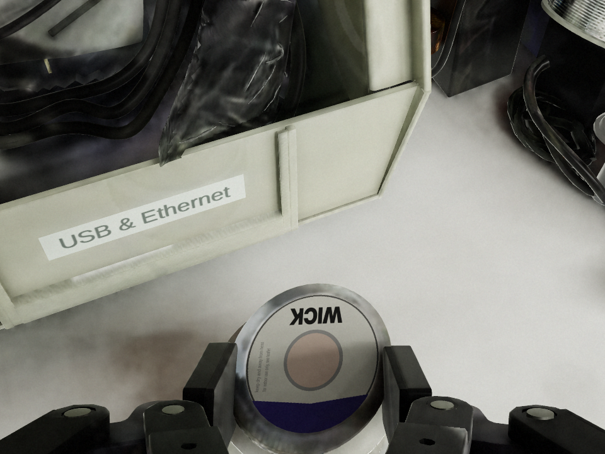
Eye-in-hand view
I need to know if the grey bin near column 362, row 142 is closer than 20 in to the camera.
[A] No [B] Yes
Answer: [B]
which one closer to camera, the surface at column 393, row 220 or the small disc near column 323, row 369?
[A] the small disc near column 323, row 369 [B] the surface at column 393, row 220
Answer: [A]
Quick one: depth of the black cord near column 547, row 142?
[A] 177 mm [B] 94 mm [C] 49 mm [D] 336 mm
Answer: [D]
